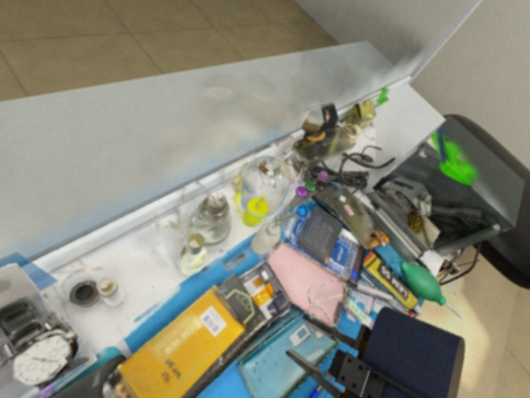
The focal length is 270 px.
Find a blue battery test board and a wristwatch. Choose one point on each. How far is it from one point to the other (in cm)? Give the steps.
Blue battery test board: at (343, 260), depth ≈ 50.0 cm
Wristwatch: at (32, 368), depth ≈ 22.8 cm
Gap in the image plane ≈ 30.6 cm
Depth gap = 50.0 - 22.8 = 27.2 cm
Total distance = √(gap in the image plane² + depth gap²) = √(30.6² + 27.2²) = 40.9 cm
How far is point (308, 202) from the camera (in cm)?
56.6
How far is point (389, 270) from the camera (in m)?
0.538
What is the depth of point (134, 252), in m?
0.394
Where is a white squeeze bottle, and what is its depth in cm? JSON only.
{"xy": [261, 239], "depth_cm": 42.2}
